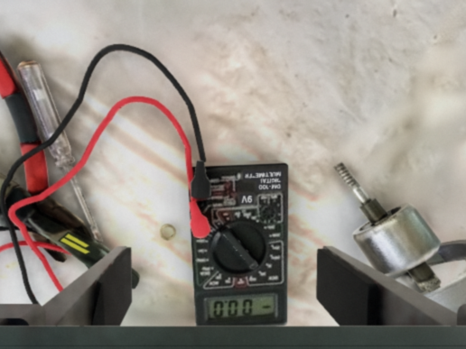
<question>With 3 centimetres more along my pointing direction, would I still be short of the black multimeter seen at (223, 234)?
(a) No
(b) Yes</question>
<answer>b</answer>
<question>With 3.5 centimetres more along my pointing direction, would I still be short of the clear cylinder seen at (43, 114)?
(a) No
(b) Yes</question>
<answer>b</answer>
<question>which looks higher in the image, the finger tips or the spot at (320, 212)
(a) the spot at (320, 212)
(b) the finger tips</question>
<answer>a</answer>
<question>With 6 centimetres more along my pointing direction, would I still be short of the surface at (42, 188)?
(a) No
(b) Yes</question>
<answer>b</answer>
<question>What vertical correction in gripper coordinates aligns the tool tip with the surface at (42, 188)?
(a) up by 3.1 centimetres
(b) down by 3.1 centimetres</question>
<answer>a</answer>
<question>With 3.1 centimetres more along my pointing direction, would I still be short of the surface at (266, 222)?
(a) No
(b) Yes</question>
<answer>b</answer>
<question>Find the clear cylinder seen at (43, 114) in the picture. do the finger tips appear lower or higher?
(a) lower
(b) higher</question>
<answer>a</answer>
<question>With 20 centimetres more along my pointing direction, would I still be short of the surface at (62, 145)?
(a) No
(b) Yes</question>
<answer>a</answer>
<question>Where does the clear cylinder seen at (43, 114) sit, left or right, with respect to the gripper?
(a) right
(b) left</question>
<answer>b</answer>
